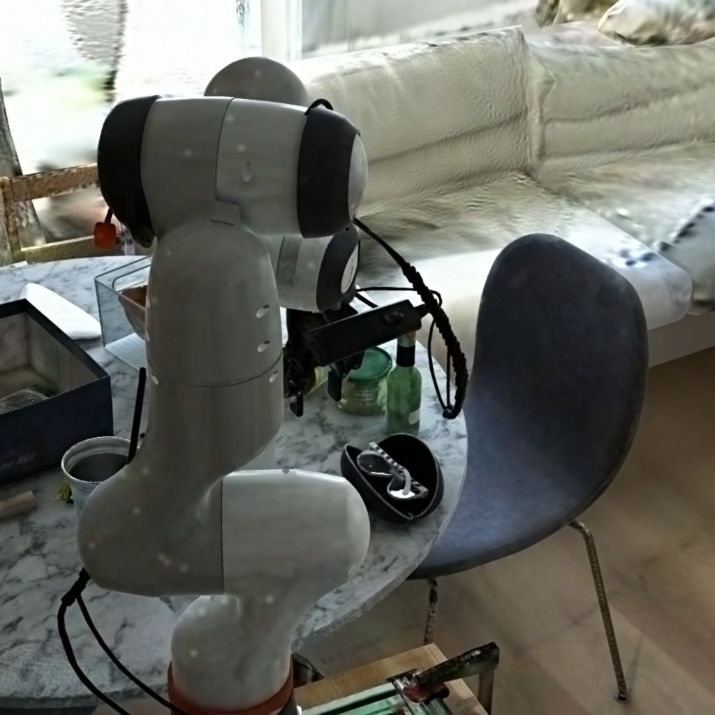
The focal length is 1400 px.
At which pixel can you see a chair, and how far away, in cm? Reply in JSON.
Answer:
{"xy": [547, 427], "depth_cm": 244.9}

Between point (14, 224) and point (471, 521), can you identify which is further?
point (14, 224)

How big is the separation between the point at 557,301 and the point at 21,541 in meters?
1.040

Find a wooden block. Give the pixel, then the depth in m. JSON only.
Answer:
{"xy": [26, 498], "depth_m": 1.824}

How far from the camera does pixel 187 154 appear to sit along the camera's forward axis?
108.7cm

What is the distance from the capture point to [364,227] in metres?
1.299

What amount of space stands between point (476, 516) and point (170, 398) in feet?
4.161

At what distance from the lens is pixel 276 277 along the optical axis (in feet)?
4.884

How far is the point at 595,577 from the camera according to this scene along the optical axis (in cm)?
241.2

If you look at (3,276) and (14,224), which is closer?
(3,276)

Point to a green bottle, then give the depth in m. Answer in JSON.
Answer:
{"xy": [401, 405], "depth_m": 1.932}

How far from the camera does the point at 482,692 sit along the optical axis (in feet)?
5.209

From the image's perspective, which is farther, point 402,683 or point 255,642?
point 402,683

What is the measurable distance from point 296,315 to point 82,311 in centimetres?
70.1

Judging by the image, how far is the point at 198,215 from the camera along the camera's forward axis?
3.573 feet

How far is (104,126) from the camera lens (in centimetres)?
111.6

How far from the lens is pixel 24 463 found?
1860 mm

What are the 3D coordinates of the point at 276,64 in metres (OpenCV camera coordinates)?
(-0.069, -0.250, 1.196)

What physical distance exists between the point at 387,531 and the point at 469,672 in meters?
0.286

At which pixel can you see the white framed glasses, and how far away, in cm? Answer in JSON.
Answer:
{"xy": [382, 462], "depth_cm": 190.4}

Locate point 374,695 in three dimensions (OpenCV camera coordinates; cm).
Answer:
(1.9, 37.2, 154.4)
